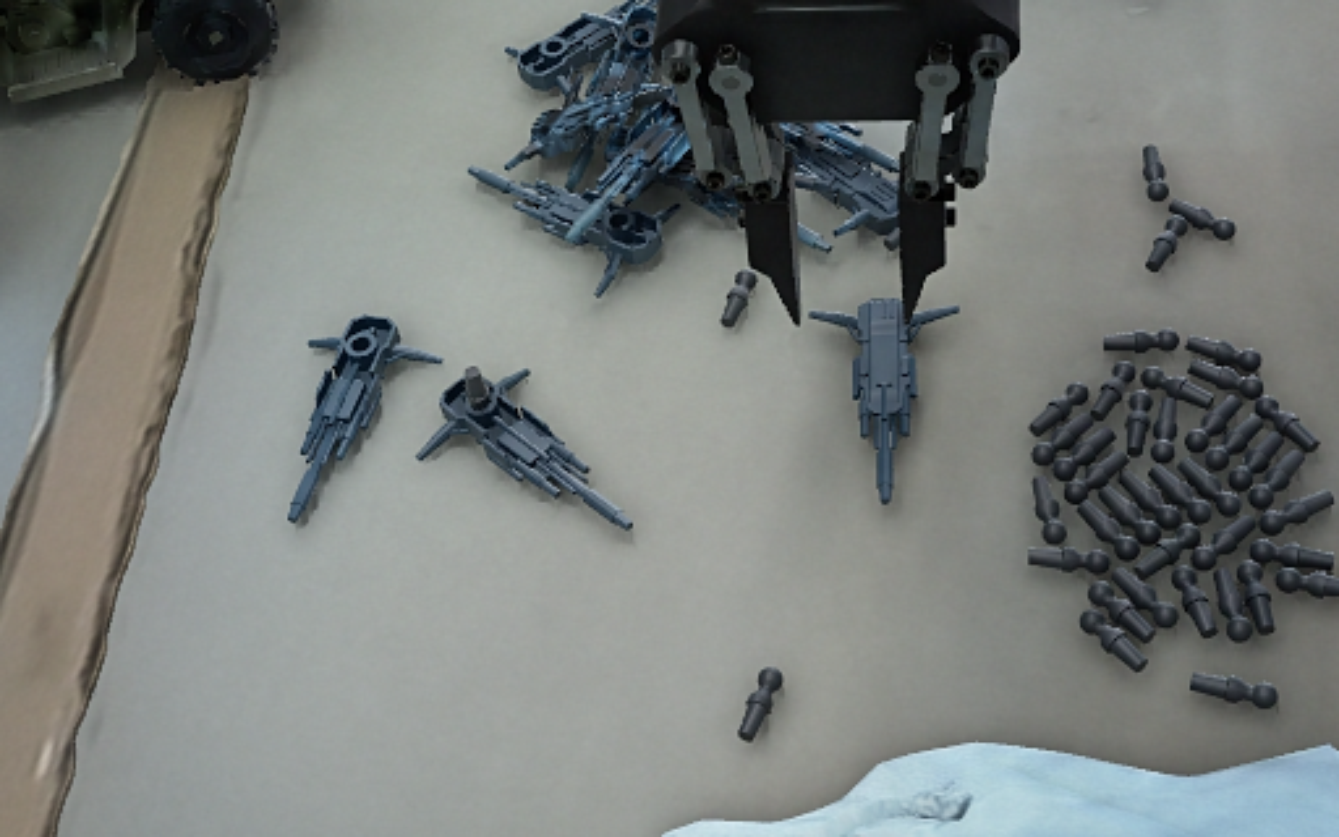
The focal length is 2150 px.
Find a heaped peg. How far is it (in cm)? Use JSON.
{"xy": [1057, 561], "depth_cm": 61.0}
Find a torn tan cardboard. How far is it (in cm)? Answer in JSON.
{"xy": [56, 498], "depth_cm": 67.2}
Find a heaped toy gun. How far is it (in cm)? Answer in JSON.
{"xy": [655, 142], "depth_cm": 70.3}
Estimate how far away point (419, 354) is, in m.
0.690
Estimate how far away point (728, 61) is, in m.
0.539
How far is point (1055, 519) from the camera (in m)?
0.620
